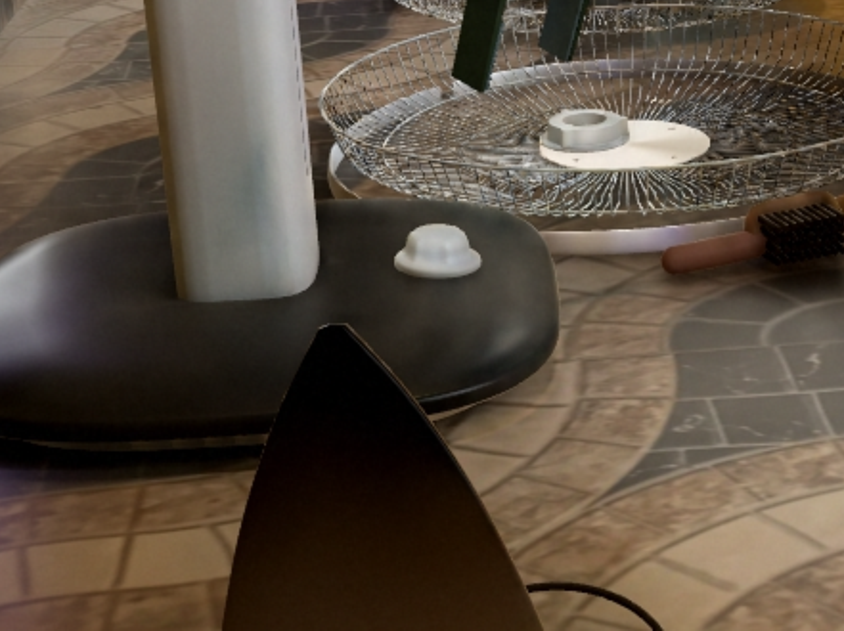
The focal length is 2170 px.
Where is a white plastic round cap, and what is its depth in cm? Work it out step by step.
Position in the image: (450, 251)
Edge pixels: (399, 251), (476, 251)
Span in the image = 476 - 399 = 77 px
Physical span ~ 4.4 cm
Depth = focal length * physical span / span in the image = 2170 * 4.4 / 77 = 124.0 cm
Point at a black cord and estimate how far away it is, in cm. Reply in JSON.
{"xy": [653, 626], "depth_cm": 90.4}
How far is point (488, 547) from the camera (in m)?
0.620
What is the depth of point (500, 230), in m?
1.322
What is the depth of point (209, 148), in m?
1.181
